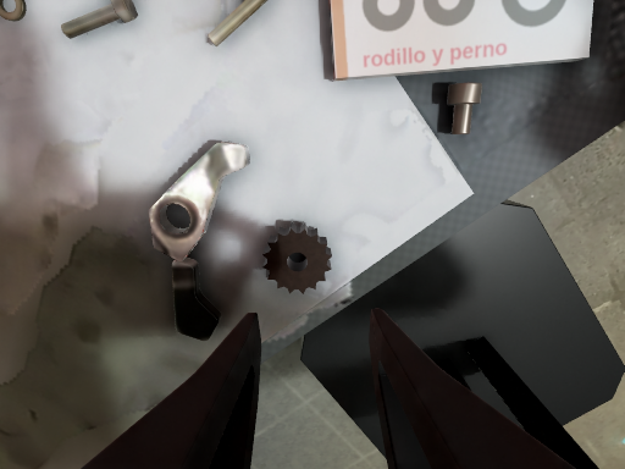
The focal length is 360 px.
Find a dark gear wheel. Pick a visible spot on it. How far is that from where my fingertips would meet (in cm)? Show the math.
Where the fingertips would meet: at (314, 325), depth ≈ 10.9 cm
Dark gear wheel: at (311, 270), depth ≈ 16.2 cm
Forward = object depth − fingertip depth = 16.2 − 10.9 = 5.3 cm
Right of the fingertips ≈ -0.1 cm
Down from the fingertips ≈ -1.2 cm
Distance = √(forward² + right² + down²) = √(5.3² + (-0.1)² + (-1.2)²) = 5.4 cm
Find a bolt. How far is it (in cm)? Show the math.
Pixel: (78, 26)
Opposite edges: (61, 28), (135, 6)
Span in pixels = √((135 − 61)² + (28 − 6)²) = 77 px
Actual span ≈ 3.1 cm
Depth = focal length × actual span / span in pixels = 360 × 3.1 / 77 = 14.5 cm
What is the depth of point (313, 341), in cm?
81.9
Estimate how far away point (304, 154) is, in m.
0.160
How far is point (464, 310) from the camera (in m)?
0.802
